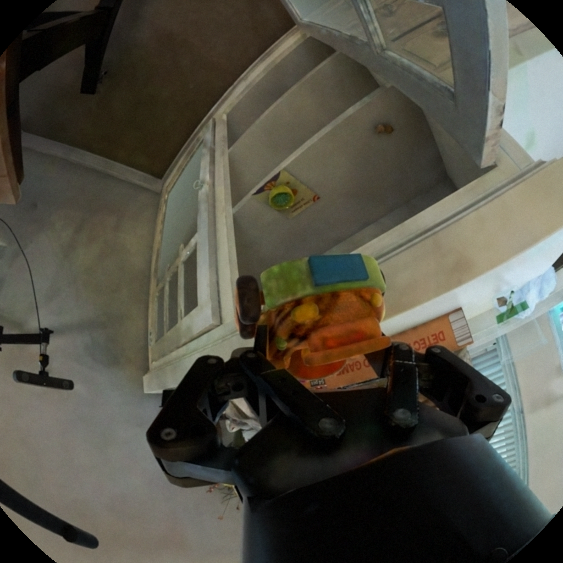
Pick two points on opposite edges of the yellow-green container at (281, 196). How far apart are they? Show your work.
Physical size: about 5.4 cm
Opposite edges: (269, 200), (292, 193)
Size in pixels = sqrt((292 - 269)^2 + (200 - 193)^2) = 24 px
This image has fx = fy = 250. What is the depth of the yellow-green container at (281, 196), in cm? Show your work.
Distance = focal length * physical size / size in pixels = 250 * 5.4 / 24 = 56.2 cm
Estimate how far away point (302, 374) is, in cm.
16.1
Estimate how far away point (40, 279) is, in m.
0.585
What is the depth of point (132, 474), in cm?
54.0
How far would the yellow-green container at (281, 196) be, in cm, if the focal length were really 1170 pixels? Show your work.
Distance = focal length * physical size / size in pixels = 1170 * 5.4 / 24 = 263.2 cm
